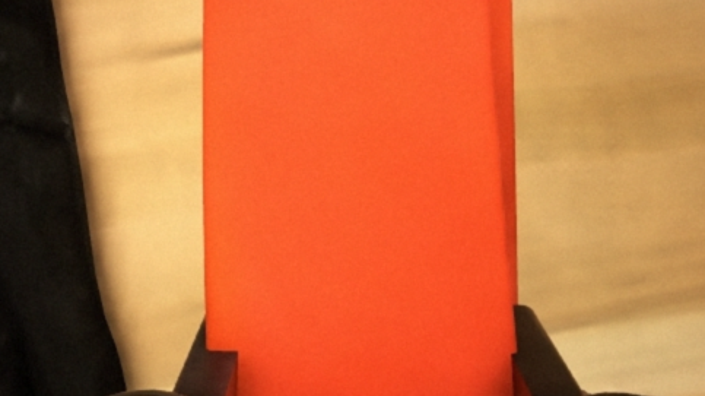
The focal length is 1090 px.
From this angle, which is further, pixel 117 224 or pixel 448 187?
pixel 117 224

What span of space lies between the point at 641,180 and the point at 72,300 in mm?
181

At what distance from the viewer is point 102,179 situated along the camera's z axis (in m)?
0.349

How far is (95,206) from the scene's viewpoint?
0.346m

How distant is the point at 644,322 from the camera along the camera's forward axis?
335 mm

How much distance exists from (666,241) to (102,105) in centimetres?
18.5

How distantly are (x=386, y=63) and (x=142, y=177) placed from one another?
0.224 meters

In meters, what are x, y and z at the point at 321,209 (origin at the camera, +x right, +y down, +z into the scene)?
(-0.004, 0.001, 0.132)

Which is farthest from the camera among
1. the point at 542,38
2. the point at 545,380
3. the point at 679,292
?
the point at 542,38

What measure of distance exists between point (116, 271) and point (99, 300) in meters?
0.012

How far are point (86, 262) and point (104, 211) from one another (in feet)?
0.067

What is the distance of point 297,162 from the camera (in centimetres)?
13.3

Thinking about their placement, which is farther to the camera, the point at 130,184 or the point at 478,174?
the point at 130,184

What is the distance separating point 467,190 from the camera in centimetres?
13.2

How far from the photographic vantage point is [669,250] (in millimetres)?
341

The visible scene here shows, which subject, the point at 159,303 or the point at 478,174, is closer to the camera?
the point at 478,174

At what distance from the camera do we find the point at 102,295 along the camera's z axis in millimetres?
339

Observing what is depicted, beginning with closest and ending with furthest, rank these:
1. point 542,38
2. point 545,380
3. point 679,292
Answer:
point 545,380, point 679,292, point 542,38

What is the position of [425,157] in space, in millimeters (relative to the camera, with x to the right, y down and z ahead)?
(9, -5, 133)

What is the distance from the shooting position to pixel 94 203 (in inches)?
13.64

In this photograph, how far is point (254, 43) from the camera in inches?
5.42

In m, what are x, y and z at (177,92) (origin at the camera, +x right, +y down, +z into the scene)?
(-0.057, -0.034, 0.356)
